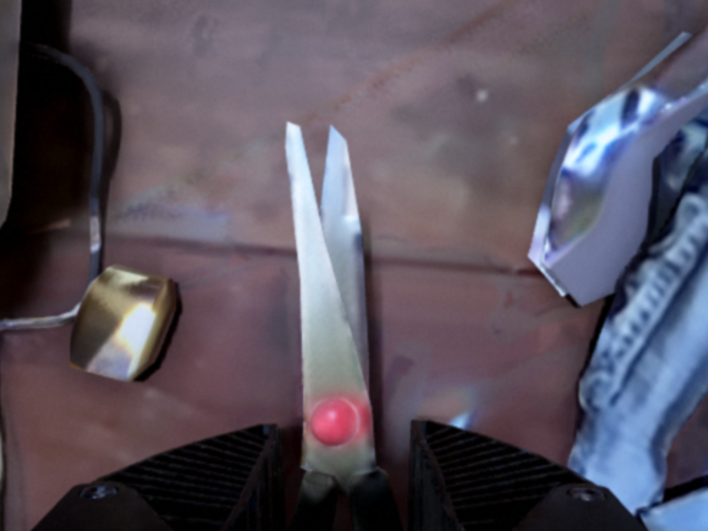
Prompt: What is the depth value of the small brass fitting at (113, 309), in cm? Number only.
Response: 21.0

Prompt: Determine whether point (140, 42) is positioned at a distance of less than 10 centimeters from the camera. (Y/N)
Response: N

Prompt: Verify: point (49, 185) has smaller depth from the camera than point (311, 511). (Y/N)
Response: N

Prompt: Checking: how far is point (149, 60) from my camera right now, in cm? Number only.
Response: 22.5

Prompt: Tell me if point (293, 35) is nearer to the camera than 11 centimeters. (Y/N)
Response: N

Prompt: How far apart, point to point, are point (49, 185) and the small brass fitting at (113, 309), in cm? Number only.
Response: 4.7

Prompt: How far away from the viewer does point (263, 152) sit, in cm? Number only.
Response: 22.6

Prompt: Range to point (628, 221), in cm? Number only.
Response: 21.7

